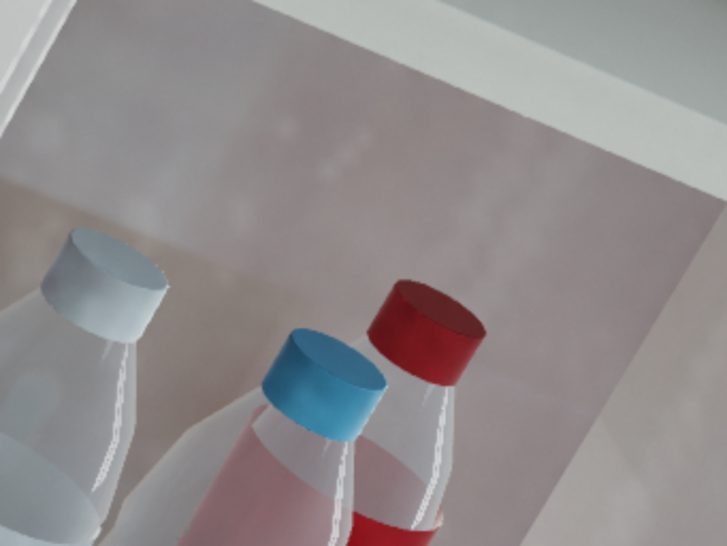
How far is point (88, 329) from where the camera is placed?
141.5 cm

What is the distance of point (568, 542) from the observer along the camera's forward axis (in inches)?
65.77

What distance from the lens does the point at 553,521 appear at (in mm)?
1683

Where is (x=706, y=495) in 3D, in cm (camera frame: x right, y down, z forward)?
(10.2, 6.6, 160.9)

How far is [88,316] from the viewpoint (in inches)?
55.68

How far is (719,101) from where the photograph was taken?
1.325 meters

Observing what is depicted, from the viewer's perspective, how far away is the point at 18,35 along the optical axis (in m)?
1.226

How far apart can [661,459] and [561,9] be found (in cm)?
33.9

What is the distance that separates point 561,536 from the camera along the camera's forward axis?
167.5 cm

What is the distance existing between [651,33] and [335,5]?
116 millimetres

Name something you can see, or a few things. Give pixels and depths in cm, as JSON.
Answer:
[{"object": "water bottle", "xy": [256, 483], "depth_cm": 143.3}]

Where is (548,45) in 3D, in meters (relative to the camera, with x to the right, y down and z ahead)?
(0.044, -0.054, 1.288)

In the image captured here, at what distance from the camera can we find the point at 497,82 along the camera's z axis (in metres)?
1.286

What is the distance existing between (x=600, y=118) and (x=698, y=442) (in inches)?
13.38
